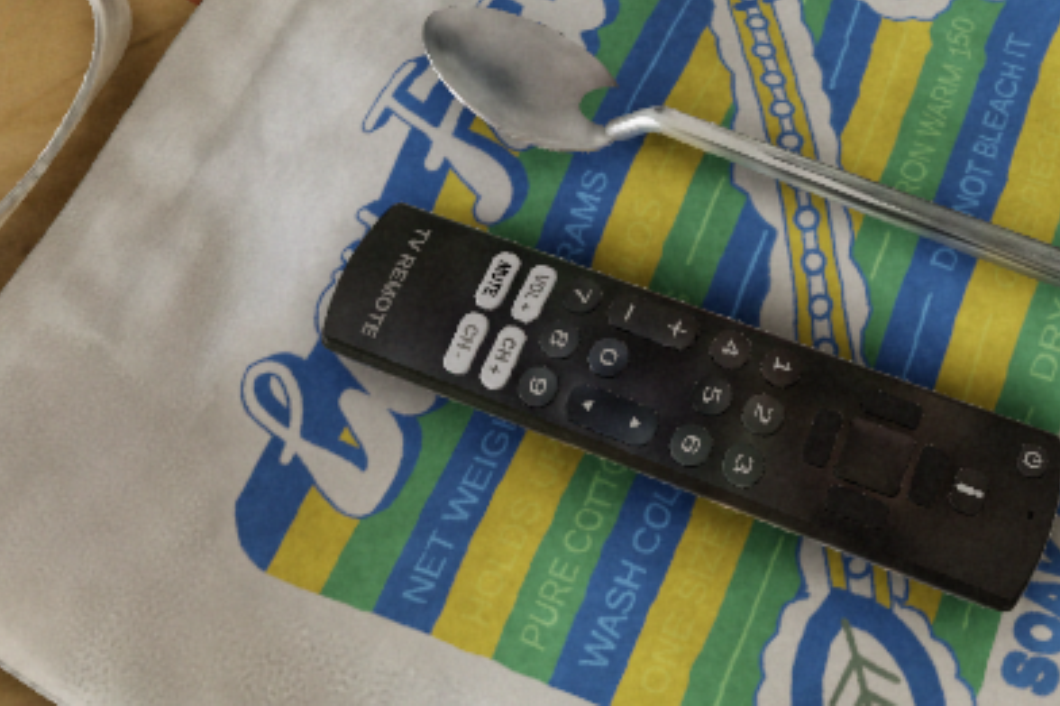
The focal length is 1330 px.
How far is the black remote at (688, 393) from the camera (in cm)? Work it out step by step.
Actual size ≈ 15.4 cm
Endpoints: (348, 262), (1051, 533)
Apparent size = √((1051 - 348)² + (533 - 262)²) = 753 px
Depth = focal length × actual size / apparent size = 1330 × 15.4 / 753 = 27.2 cm
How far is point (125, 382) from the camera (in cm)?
29.6
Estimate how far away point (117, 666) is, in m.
0.274
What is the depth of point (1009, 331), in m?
0.278
